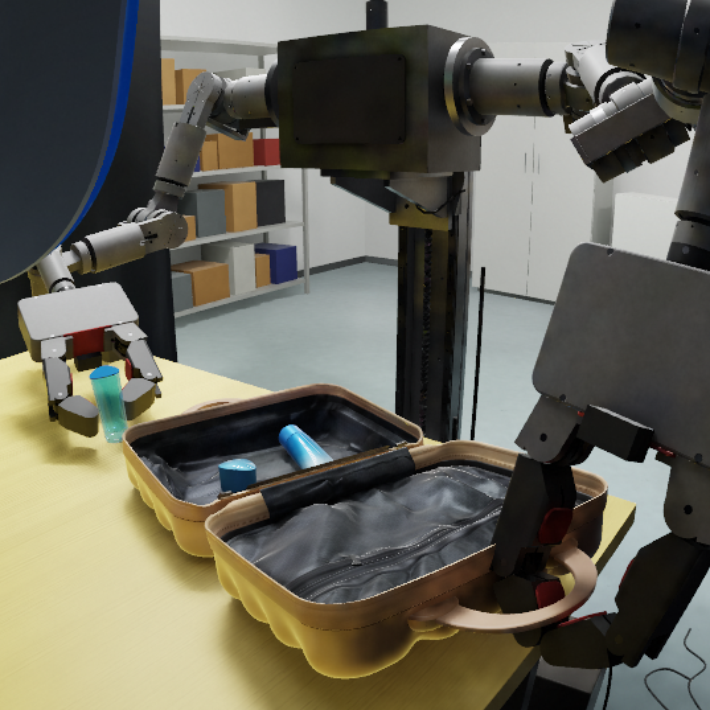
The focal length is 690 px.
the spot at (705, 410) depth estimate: 38 centimetres
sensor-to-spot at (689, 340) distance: 39 centimetres
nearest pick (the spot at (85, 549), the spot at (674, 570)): The spot at (674, 570)
